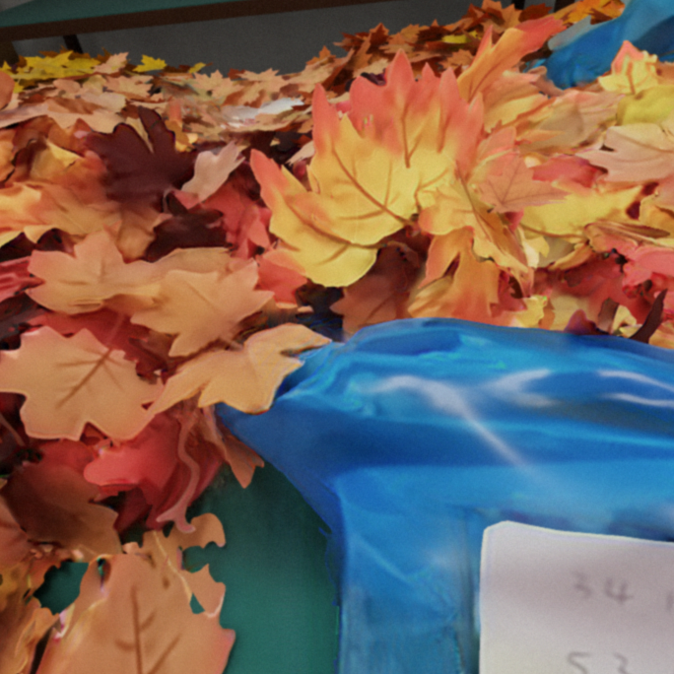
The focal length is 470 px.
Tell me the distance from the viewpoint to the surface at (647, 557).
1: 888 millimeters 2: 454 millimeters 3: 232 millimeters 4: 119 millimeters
4
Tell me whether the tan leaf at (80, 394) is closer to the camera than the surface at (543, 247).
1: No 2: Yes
2
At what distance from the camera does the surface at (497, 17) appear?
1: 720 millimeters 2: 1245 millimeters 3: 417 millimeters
1
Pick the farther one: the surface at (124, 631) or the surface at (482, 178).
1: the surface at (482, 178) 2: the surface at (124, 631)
1
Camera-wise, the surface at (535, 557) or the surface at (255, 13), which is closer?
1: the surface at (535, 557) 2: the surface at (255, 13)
1
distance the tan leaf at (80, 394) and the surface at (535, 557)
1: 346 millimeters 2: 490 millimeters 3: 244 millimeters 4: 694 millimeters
3
